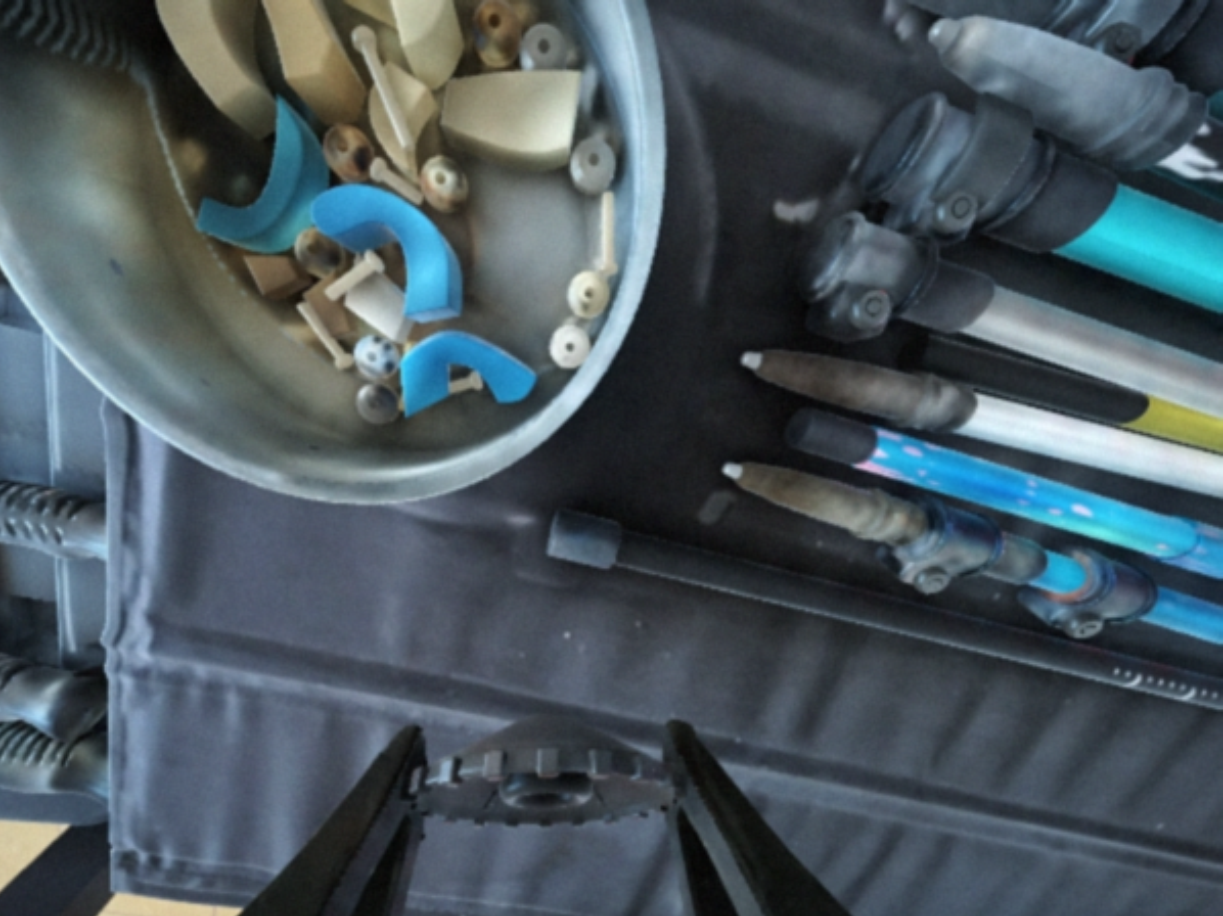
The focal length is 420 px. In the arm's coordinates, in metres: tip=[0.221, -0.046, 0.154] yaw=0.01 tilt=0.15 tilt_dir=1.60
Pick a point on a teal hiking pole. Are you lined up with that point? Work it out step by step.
Teal hiking pole: at (937, 156)
Spot straight below the gripper: (548, 578)
Error right in the image ≈ 0.103 m
Error up in the image ≈ 0.136 m
Image right, in the arm's axes = (cos(yaw), sin(yaw)) = (cos(0.01), sin(0.01)) = (1.000, 0.010)
Image up, in the arm's axes = (-sin(yaw), cos(yaw)) = (-0.010, 1.000)
Move = error right × image right + error up × image up = 0.103 × (1.000, 0.010) + 0.136 × (-0.010, 1.000) = (0.102, 0.137) m
New position = tip + move = (0.221, -0.046) + (0.102, 0.137) = (0.323, 0.091) m
Length of the move = √(0.102² + 0.137²) = 0.171 m
Lined up (within 0.02 m)? 0.171 ≥ 0.02, so no
